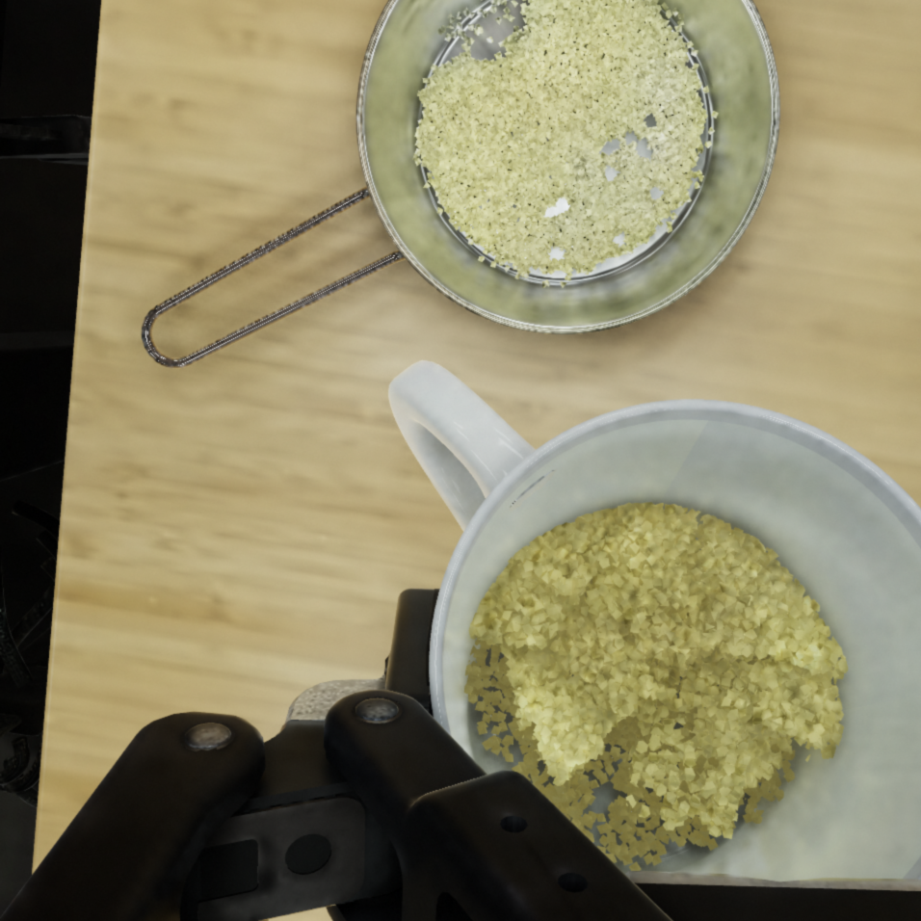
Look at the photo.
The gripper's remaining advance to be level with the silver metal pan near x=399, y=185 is 0.159 metres.
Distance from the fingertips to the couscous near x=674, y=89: 0.195 metres.
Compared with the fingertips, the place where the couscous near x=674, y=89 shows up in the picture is higher.
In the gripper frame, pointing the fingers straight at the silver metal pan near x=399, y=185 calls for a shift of 0.053 metres to the left and 0.071 metres up.
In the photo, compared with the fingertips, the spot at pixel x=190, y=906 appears lower.
